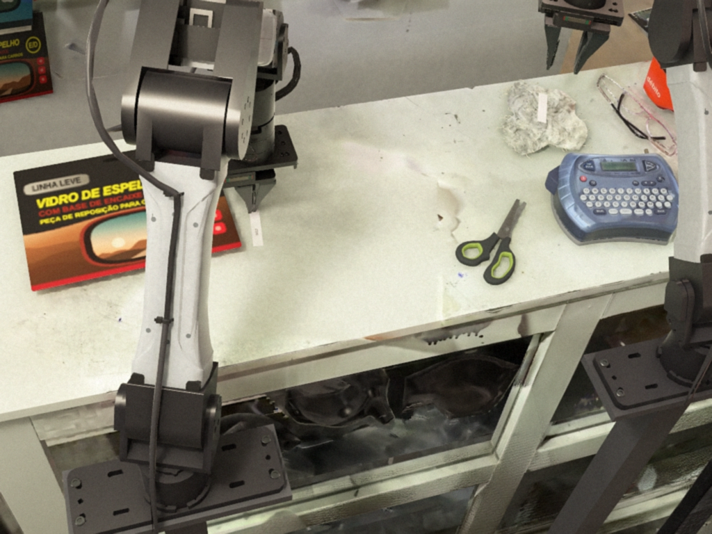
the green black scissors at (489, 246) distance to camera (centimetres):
110.9
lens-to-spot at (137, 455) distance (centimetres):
80.8
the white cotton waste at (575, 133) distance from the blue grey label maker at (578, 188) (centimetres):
14.0
